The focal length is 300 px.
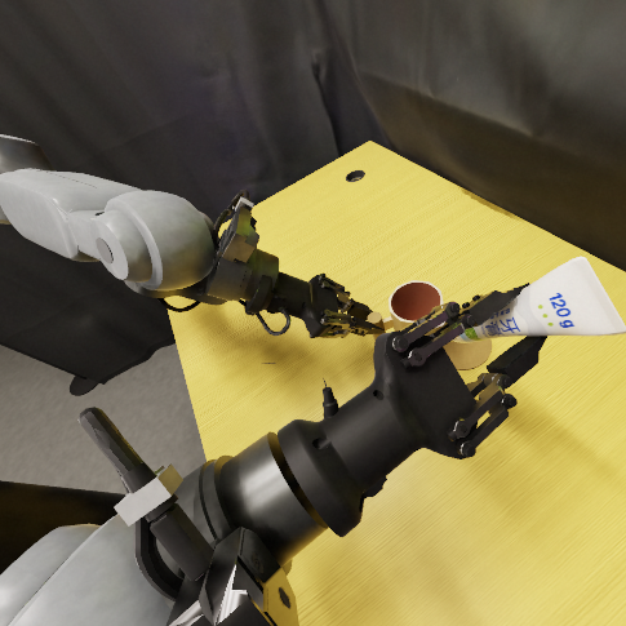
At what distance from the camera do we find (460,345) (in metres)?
0.47

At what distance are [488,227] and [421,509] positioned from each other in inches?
23.00

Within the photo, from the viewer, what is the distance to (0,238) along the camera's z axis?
4.633 feet

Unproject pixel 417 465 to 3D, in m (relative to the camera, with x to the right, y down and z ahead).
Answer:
(0.166, 0.229, 0.393)

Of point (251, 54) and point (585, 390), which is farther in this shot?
point (251, 54)

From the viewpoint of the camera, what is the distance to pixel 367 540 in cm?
36.7

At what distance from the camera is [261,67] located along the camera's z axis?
1.18m

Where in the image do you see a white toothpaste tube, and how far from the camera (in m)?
[549,311], 0.163 m

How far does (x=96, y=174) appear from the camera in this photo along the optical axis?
1350 mm

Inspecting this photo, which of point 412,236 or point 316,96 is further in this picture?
point 316,96

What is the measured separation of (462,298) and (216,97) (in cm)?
117.5

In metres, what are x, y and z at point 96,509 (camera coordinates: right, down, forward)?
(-0.315, 0.316, 0.524)

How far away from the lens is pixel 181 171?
4.561 feet

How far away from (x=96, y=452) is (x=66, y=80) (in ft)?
5.02

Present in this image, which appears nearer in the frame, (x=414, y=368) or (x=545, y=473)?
(x=414, y=368)

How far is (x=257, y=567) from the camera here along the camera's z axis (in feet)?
0.36

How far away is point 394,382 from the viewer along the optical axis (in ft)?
0.54

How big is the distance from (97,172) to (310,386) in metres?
1.25
